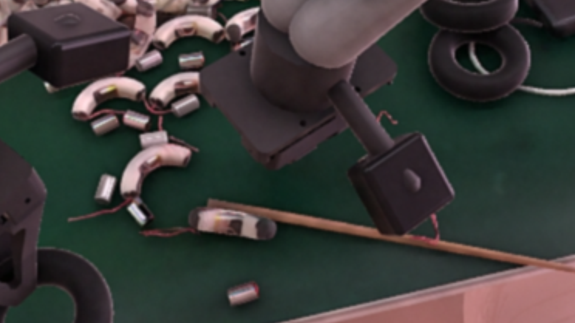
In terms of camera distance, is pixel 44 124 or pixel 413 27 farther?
pixel 413 27

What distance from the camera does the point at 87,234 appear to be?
47.4cm

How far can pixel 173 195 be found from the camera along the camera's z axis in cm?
49.1

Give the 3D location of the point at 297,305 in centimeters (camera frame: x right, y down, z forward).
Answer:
(0.6, 9.2, 45.6)

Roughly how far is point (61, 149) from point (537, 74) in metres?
0.365

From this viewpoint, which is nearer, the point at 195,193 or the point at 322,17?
the point at 322,17

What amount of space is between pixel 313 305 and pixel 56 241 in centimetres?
17.8

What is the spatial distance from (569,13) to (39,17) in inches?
16.38

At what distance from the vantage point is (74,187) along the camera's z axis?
491 mm

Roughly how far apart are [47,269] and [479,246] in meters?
0.282

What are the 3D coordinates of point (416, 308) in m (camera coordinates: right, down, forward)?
(0.217, 0.250, 1.225)

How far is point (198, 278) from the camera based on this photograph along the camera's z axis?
46.2 centimetres

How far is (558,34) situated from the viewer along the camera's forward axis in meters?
0.562

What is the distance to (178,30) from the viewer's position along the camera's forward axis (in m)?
0.548

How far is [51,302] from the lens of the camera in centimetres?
45.0

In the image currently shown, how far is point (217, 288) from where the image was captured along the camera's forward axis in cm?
45.9
